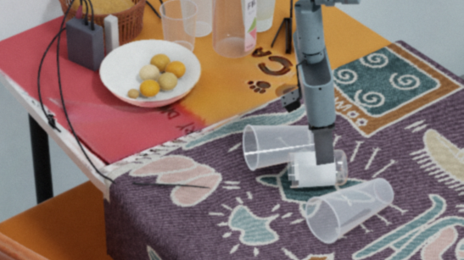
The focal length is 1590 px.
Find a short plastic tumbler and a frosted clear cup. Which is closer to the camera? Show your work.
Short plastic tumbler: pixel (174, 19), depth: about 295.3 cm
Frosted clear cup: pixel (325, 219), depth: about 260.4 cm
Compare the depths: 260.4 < 295.3
Answer: frosted clear cup
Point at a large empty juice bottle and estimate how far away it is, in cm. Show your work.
Position in the image: (243, 7)
Edges: (212, 4), (256, 4)
Span in pixels = 256 - 212 = 44 px
Actual span: about 8.3 cm
Distance from the camera = focal length * actual span / span in pixels = 1590 * 8.3 / 44 = 299.9 cm
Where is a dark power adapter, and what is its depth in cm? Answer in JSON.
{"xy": [89, 49], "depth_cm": 295.4}
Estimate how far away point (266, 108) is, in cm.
284.0
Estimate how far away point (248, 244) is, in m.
2.568
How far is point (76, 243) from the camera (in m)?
2.947
